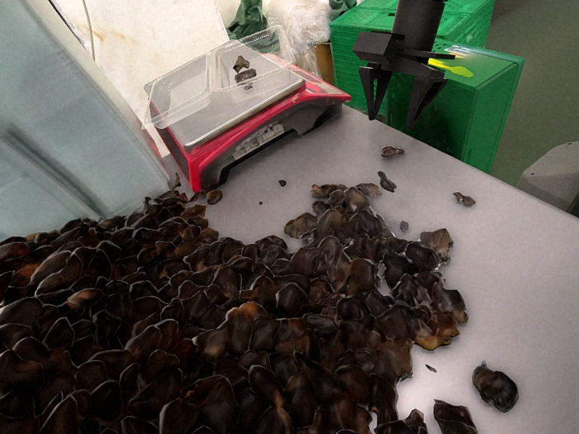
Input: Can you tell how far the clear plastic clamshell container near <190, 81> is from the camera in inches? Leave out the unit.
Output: 23.6
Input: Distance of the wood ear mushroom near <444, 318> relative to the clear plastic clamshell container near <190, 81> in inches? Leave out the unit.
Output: 22.5
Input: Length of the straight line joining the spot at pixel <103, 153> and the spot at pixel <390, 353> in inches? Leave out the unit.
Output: 17.6
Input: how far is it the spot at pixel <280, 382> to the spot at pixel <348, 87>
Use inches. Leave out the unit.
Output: 67.3
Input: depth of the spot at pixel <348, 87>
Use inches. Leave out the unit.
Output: 68.3
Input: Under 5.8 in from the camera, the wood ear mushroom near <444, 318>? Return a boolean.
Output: false
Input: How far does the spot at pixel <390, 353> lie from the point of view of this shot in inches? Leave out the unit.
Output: 12.1
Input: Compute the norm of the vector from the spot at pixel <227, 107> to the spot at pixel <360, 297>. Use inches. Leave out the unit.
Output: 14.5
